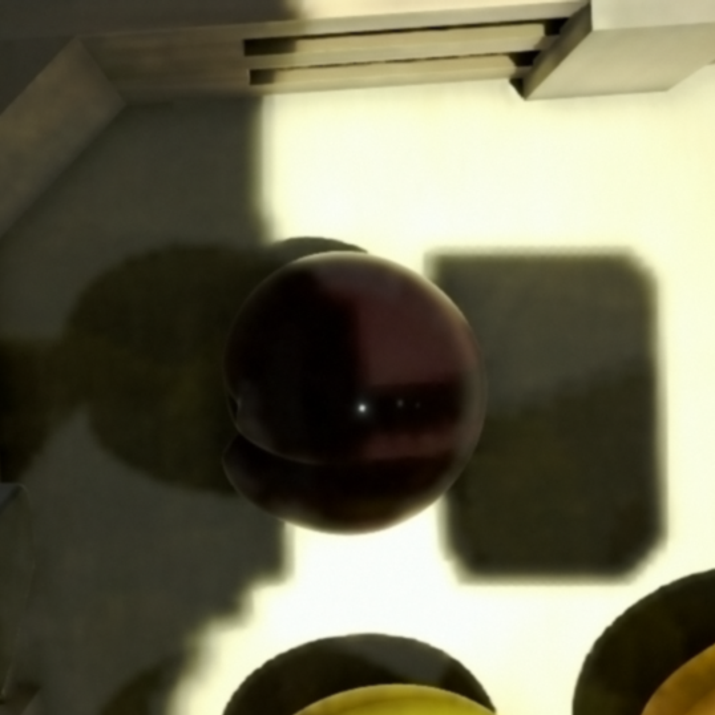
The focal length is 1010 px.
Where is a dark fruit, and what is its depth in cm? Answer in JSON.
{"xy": [364, 398], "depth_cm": 16.2}
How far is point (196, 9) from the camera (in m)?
0.16
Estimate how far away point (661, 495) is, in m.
0.21
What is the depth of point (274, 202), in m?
0.21
